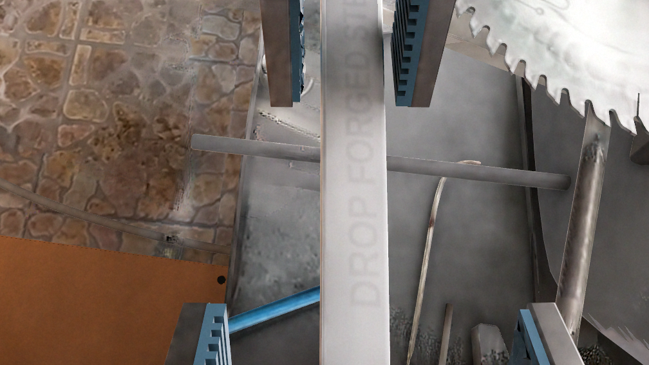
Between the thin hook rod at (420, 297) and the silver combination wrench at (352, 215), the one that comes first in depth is the silver combination wrench.
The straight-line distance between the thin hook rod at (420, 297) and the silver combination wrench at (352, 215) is 14 inches.
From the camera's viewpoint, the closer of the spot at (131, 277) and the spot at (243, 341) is the spot at (243, 341).
